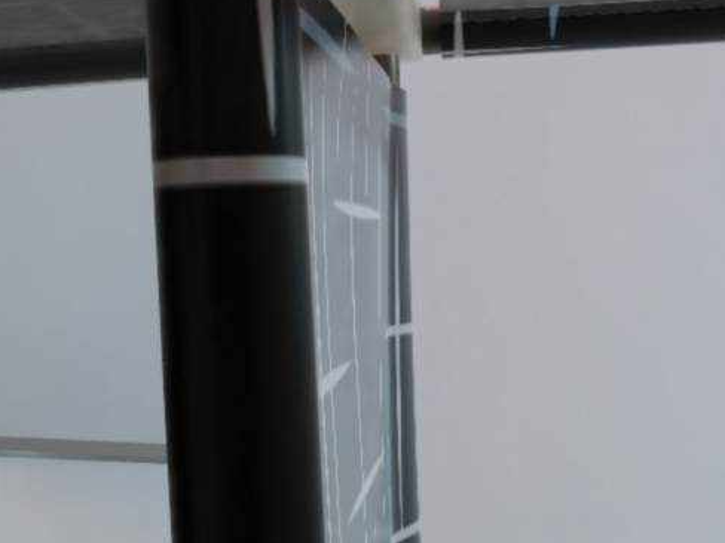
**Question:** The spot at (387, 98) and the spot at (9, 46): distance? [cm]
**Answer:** around 9.1 centimetres

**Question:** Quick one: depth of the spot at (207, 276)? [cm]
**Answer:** around 13.0 centimetres

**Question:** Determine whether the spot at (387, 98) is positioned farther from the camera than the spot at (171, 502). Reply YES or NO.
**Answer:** YES

